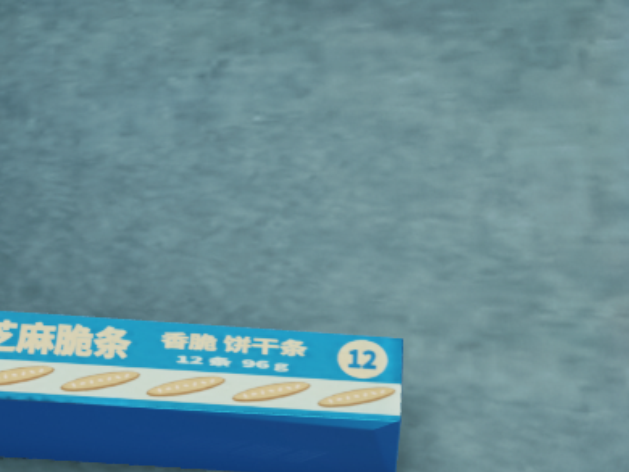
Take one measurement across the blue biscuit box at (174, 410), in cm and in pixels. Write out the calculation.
Actual size ≈ 6.7 cm
Endpoints: (171, 467), (181, 324)
Size in pixels = √((181 - 171)² + (467 - 324)²) = 143 px
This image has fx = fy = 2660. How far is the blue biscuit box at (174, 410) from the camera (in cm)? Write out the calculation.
Depth = focal length · actual size / size in pixels = 2660 · 6.7 / 143 = 124.6 cm
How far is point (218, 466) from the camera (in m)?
1.248
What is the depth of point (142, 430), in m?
1.231
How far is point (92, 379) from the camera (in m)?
1.225
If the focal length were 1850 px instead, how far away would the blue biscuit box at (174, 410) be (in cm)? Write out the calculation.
Depth = focal length · actual size / size in pixels = 1850 · 6.7 / 143 = 86.7 cm
